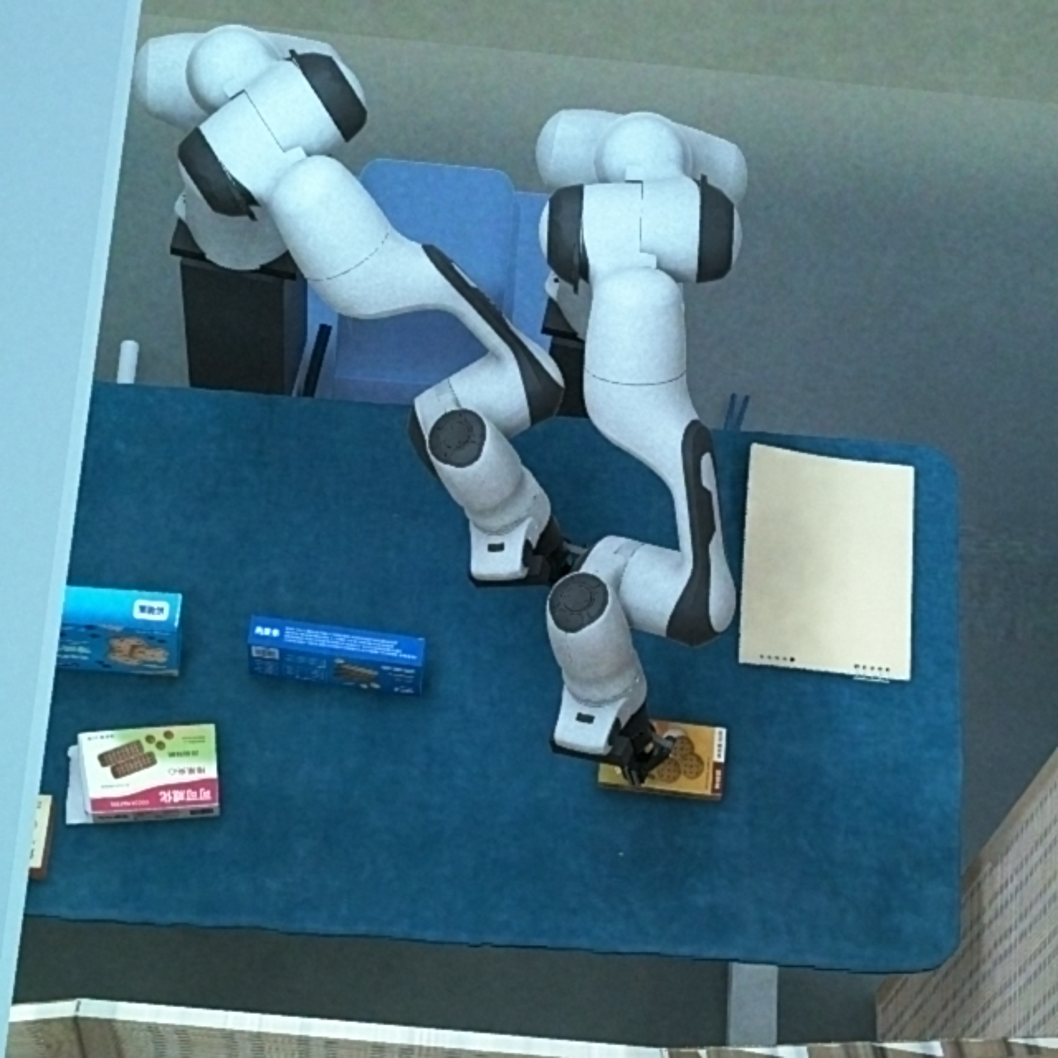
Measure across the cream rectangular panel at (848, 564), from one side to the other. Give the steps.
Actual span ≈ 21.7 cm
Edges: (744, 558), (912, 568)
Span in the image = √((912 - 744)² + (568 - 558)²) = 168 px
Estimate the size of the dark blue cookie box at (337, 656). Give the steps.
Actual span ≈ 21.1 cm
Edges: (248, 644), (423, 668)
Span in the image = √((423 - 248)² + (668 - 644)²) = 177 px
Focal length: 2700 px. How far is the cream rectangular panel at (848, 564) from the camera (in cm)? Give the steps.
Depth = focal length · actual span / span in the image = 2700 · 21.7 / 168 = 348.8 cm
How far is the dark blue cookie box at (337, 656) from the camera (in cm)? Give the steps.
Depth = focal length · actual span / span in the image = 2700 · 21.1 / 177 = 321.9 cm
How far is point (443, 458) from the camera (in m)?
2.991
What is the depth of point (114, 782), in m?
3.211
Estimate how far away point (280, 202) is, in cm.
290.4
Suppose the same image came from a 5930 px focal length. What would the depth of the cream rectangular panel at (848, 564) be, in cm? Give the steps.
Depth = focal length · actual span / span in the image = 5930 · 21.7 / 168 = 766.0 cm
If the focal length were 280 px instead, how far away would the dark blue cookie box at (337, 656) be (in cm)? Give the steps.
Depth = focal length · actual span / span in the image = 280 · 21.1 / 177 = 33.4 cm
